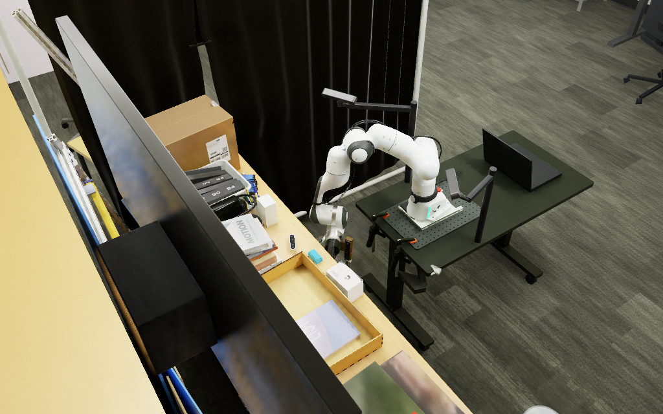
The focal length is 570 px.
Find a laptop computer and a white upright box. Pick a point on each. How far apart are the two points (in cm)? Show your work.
Laptop computer: pixel (528, 178), depth: about 292.4 cm
White upright box: pixel (267, 213), depth: about 249.4 cm
Gap in the image plane: about 129.8 cm
Depth gap = 292.4 - 249.4 = 43.0 cm
Distance = sqrt(gap in the image plane^2 + depth gap^2) = sqrt(129.8^2 + 43.0^2) = 136.7 cm
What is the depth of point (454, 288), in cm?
348.5
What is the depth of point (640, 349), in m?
3.156
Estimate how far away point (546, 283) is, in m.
3.503
